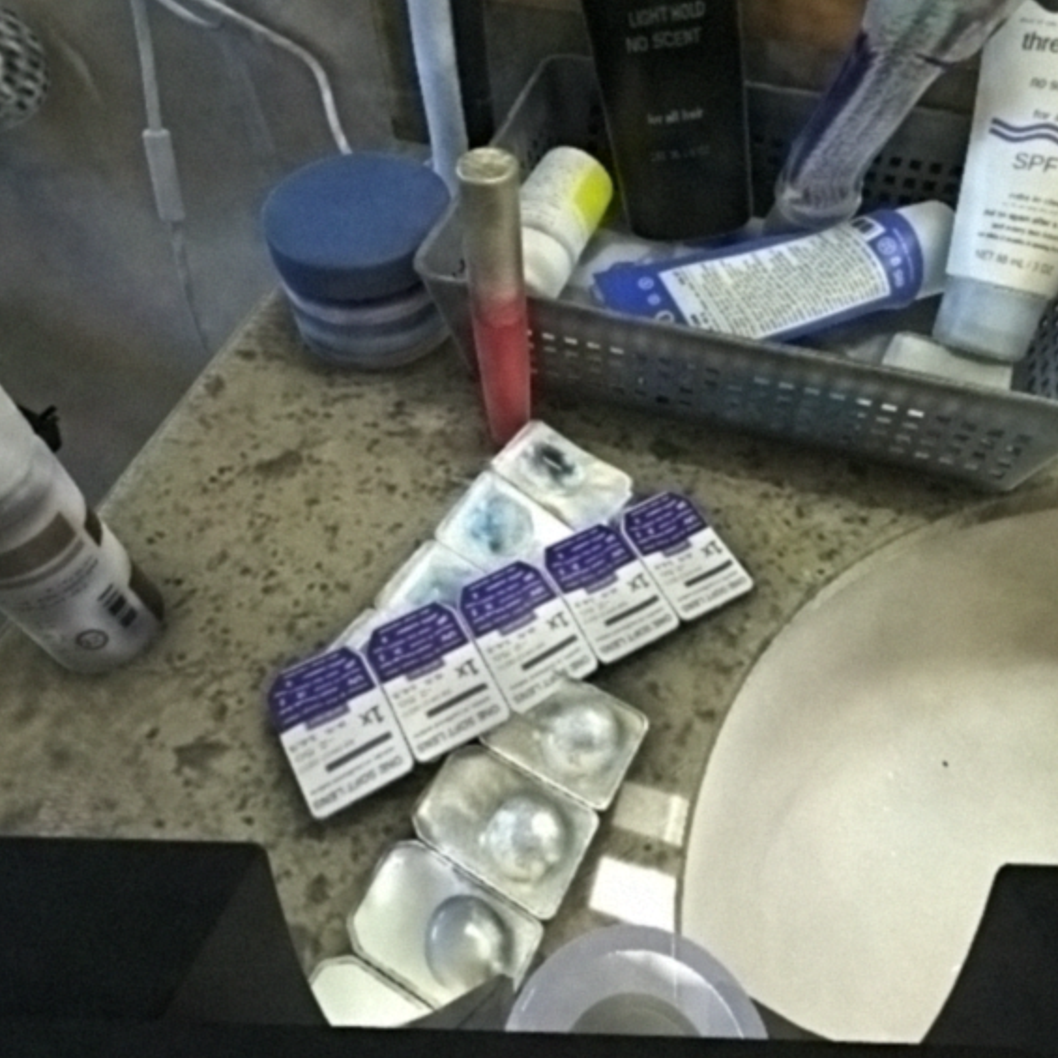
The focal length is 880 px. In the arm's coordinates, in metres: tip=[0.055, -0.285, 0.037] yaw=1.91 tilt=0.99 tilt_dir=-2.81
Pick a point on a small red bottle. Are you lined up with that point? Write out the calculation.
Small red bottle: at (512, 407)
Spot straight below the gripper: (598, 1049)
Gap right in the image ≈ -0.033 m
Gap up in the image ≈ 0.181 m
Image right, in the arm's axes = (cos(yaw), sin(yaw)) = (cos(1.91), sin(1.91)) = (-0.333, 0.943)
Image up, in the arm's axes = (-sin(yaw), cos(yaw)) = (-0.943, -0.333)
Move = gap right × image right + gap up × image up = -0.033 × (-0.333, 0.943) + 0.181 × (-0.943, -0.333) = (-0.160, -0.091) m
Target = tip + move = (0.055, -0.285) + (-0.160, -0.091) = (-0.105, -0.376) m
Distance to move = √((-0.160)² + (-0.091)²) = 0.184 m
Lined up (within 0.02 m)? 0.184 ≥ 0.02, so no
